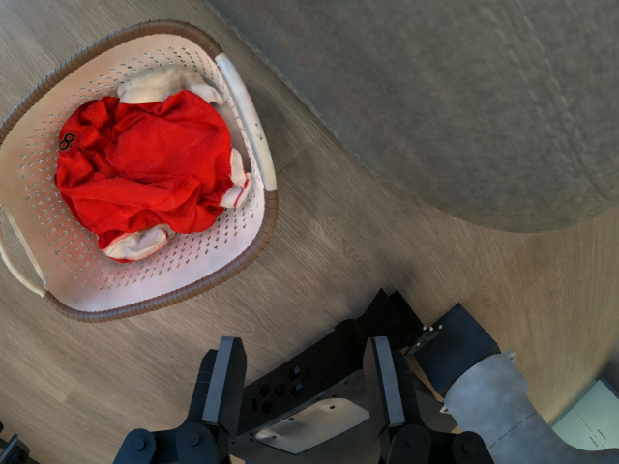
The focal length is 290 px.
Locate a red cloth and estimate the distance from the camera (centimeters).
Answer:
(108, 176), 26.4 centimeters

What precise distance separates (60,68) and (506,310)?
0.893 m

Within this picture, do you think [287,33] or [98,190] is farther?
[98,190]

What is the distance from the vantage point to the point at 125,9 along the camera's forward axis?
0.799ft

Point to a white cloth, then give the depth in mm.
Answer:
(137, 87), 241 mm

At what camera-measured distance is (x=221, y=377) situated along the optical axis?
3.51 inches

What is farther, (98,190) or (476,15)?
(98,190)

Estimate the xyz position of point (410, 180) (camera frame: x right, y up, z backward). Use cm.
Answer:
(6.2, 3.2, -17.1)

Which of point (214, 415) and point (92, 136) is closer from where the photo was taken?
point (214, 415)

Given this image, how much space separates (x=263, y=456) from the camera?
410 millimetres

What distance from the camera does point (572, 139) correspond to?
6.7cm

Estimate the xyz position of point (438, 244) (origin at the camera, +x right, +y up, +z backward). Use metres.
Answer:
(0.222, -0.021, -0.469)

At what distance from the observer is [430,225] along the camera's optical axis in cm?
45.0

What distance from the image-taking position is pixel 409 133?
0.121 metres

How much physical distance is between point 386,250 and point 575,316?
1.014 meters

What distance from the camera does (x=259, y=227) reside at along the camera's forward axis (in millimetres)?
241

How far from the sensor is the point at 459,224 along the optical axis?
46.2 cm

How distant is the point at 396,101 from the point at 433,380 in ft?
1.688

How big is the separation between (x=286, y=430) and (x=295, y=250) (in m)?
0.288
